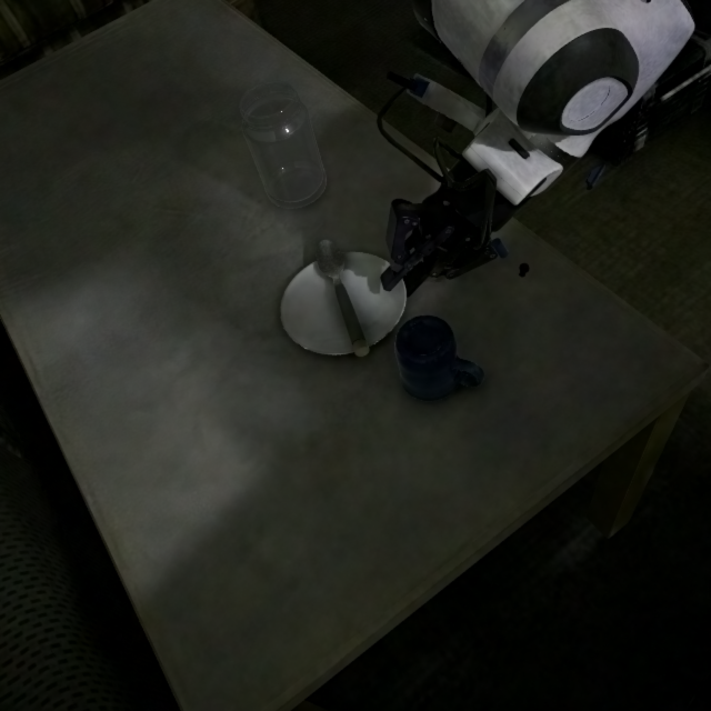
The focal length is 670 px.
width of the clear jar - 3.0 inches
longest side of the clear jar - 5.9 inches
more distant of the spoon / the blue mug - the spoon
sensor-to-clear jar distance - 29.0 inches
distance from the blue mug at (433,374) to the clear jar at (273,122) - 13.4 inches
